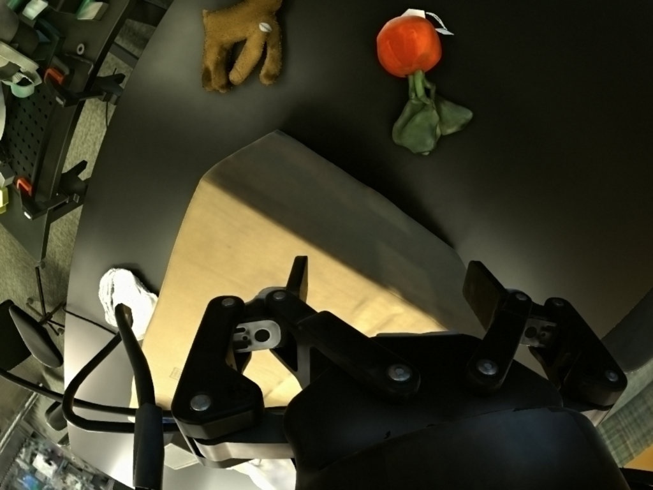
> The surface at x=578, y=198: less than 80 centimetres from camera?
yep
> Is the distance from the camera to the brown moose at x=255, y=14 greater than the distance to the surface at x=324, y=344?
yep
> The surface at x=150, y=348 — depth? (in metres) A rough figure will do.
Maybe 0.27 metres.
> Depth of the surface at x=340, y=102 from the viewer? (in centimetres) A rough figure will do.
About 40 centimetres.
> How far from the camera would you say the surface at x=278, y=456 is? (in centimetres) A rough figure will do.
Roughly 7 centimetres from the viewpoint.
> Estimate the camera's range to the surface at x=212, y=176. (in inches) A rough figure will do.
The depth is 8 inches.
